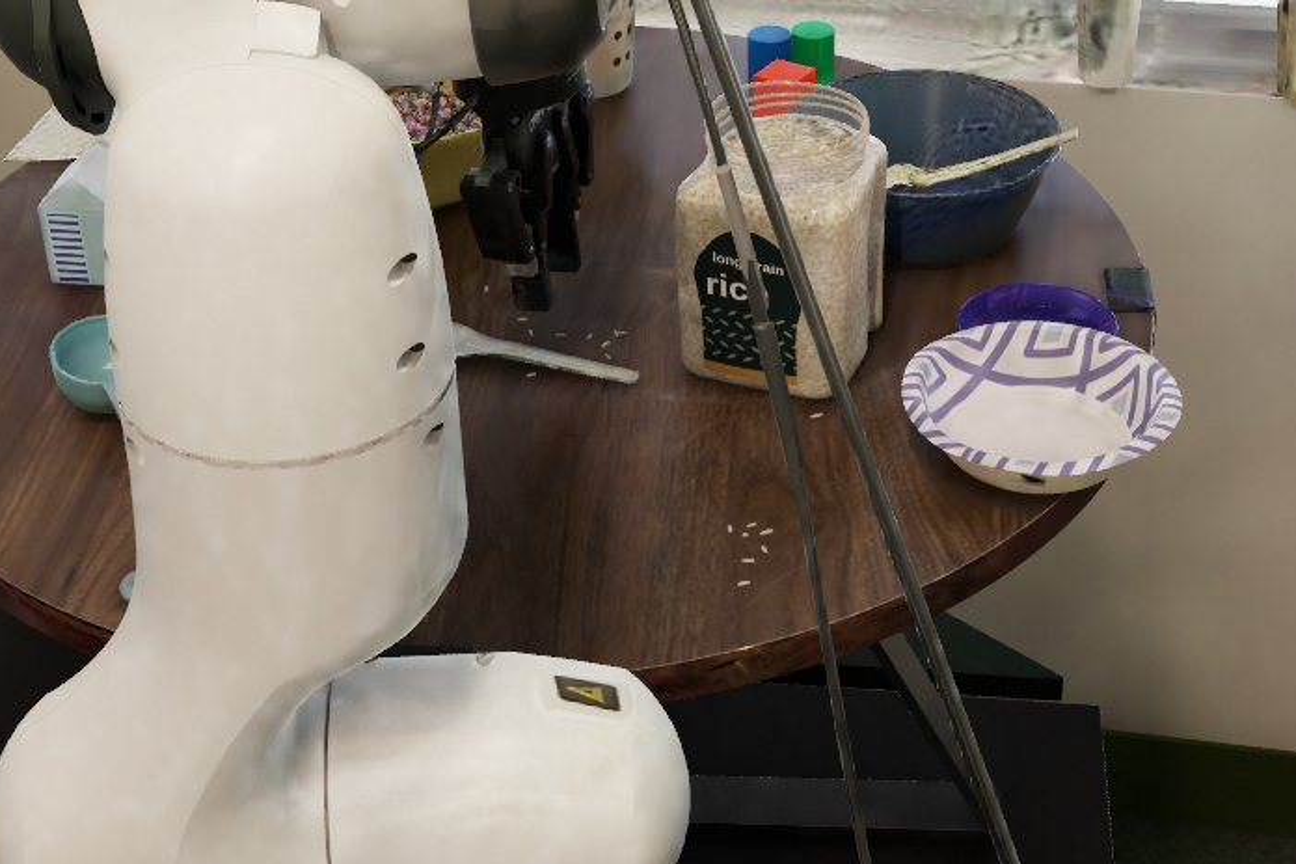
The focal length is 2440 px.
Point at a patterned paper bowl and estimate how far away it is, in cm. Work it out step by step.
Position in the image: (1077, 434)
Endpoints: (905, 406), (1181, 406)
Apparent size = 1181 − 905 = 276 px
True size ≈ 14.5 cm
Depth = focal length × true size / apparent size = 2440 × 14.5 / 276 = 128.2 cm
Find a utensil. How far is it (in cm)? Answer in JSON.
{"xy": [900, 172], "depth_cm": 151.6}
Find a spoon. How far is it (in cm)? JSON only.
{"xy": [468, 339], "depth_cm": 142.6}
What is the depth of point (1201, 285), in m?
2.253
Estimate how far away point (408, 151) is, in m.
0.751
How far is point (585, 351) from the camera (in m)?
1.419
